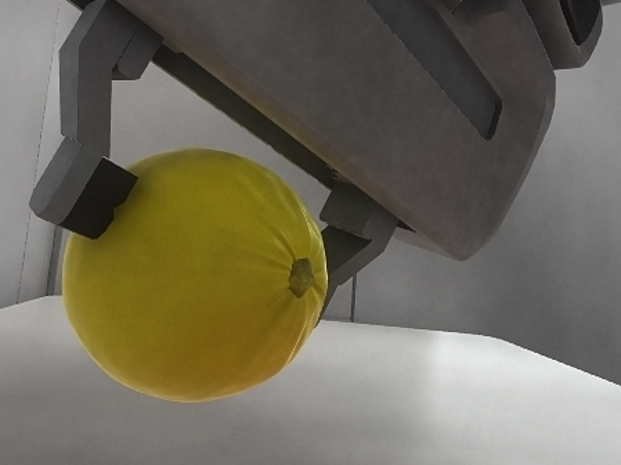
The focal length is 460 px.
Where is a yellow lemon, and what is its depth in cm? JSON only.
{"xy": [168, 271], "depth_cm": 9.3}
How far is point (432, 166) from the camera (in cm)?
14.6
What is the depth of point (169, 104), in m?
0.66
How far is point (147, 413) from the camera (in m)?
0.24
